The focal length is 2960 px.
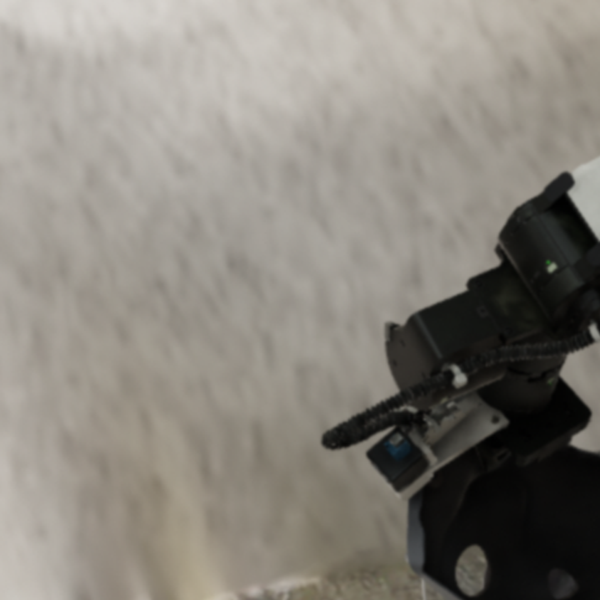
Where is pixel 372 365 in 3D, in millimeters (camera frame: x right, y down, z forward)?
(62, 56, 2541)

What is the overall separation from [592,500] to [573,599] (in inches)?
3.17

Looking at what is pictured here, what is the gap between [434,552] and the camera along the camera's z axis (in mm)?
2039

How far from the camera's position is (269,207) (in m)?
2.61

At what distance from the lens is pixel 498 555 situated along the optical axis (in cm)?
209.9

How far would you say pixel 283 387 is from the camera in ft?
8.31

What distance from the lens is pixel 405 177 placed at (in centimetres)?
261.5

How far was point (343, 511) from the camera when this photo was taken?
2.49 m

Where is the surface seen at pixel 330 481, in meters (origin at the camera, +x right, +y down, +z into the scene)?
(0.026, 0.153, 2.498)

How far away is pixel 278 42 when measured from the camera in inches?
105.26

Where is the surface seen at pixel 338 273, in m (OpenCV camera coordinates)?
(0.034, -0.023, 2.578)

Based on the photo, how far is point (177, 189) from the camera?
2.62 meters

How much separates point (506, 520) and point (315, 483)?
15.90 inches

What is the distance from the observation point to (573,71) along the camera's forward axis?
2654 millimetres
